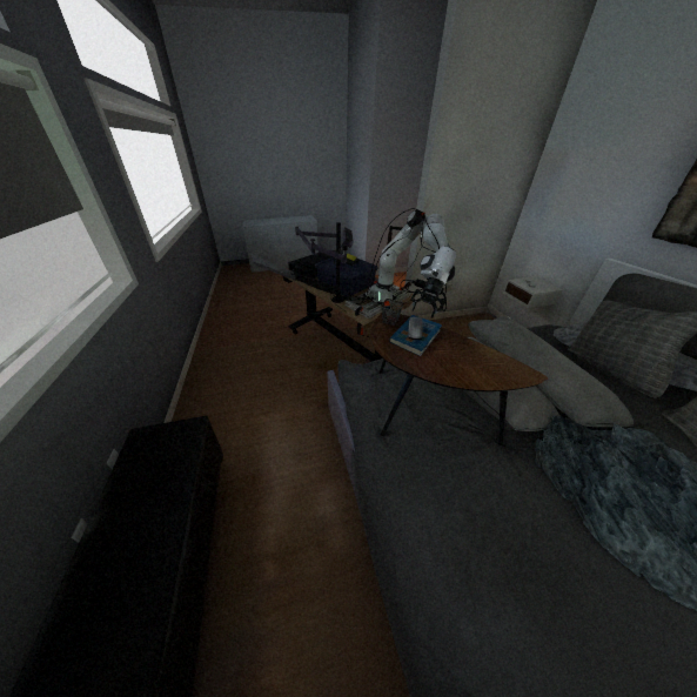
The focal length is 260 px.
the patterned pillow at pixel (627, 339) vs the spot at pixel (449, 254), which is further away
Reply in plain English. Between the patterned pillow at pixel (627, 339) and the spot at pixel (449, 254), the greater distance from the camera belongs to the patterned pillow at pixel (627, 339).
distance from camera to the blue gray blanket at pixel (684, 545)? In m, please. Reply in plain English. From where the picture was taken, the blue gray blanket at pixel (684, 545) is about 1.21 m away.
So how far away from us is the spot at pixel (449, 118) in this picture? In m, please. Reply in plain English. Relative to the camera, the spot at pixel (449, 118) sits at a depth of 1.91 m.
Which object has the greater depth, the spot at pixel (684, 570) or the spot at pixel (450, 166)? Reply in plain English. When the spot at pixel (684, 570) and the spot at pixel (450, 166) are compared by camera distance, the farther is the spot at pixel (450, 166).
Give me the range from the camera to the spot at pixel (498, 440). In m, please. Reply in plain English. Looking through the camera, the spot at pixel (498, 440) is about 1.54 m away.
